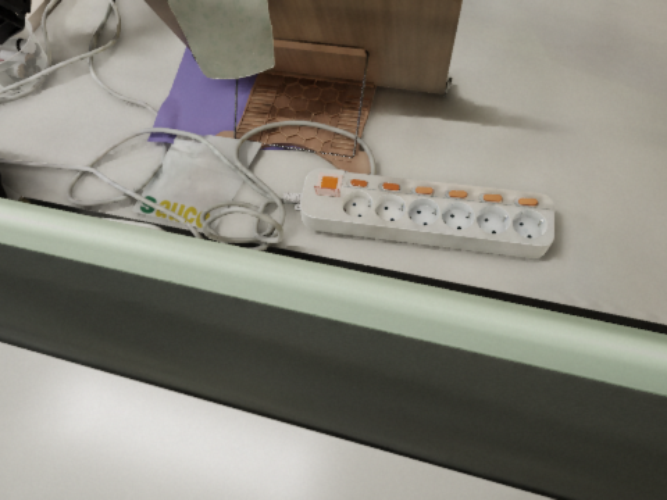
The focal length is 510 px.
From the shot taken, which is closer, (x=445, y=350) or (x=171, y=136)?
(x=445, y=350)

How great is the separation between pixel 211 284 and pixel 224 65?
0.524 m

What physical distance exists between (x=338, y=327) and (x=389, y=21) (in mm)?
469

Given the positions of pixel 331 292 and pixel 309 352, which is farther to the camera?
pixel 309 352

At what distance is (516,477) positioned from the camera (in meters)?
0.505

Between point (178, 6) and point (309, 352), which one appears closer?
point (309, 352)

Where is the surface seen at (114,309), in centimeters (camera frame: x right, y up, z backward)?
(-14.0, -3.8, -31.8)

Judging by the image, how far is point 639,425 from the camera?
24.7cm

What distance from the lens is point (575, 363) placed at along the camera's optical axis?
0.684 ft

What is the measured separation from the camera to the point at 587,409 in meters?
0.245

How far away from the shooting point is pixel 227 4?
1.898 ft

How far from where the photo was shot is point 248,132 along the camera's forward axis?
74.8cm

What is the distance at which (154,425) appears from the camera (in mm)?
595

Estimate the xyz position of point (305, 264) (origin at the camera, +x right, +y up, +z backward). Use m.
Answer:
(-0.013, -0.007, -0.234)

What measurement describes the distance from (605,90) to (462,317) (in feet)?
2.272

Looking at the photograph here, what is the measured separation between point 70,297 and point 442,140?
569 mm

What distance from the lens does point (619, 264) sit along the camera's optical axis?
650 mm
